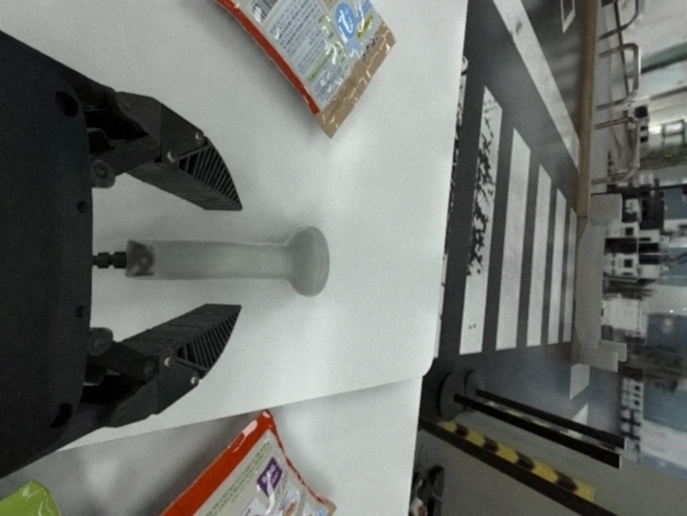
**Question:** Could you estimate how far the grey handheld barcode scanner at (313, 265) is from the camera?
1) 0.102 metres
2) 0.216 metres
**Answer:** 2)

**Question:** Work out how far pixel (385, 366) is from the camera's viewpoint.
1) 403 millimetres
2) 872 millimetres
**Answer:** 1)

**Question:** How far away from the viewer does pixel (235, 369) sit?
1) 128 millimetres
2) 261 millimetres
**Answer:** 2)

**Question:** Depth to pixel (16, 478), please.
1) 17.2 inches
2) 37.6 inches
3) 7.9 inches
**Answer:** 3)

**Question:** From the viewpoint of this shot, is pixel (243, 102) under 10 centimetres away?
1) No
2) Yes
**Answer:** 1)

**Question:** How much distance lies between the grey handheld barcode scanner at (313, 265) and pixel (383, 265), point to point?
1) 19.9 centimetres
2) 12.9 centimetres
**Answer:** 1)

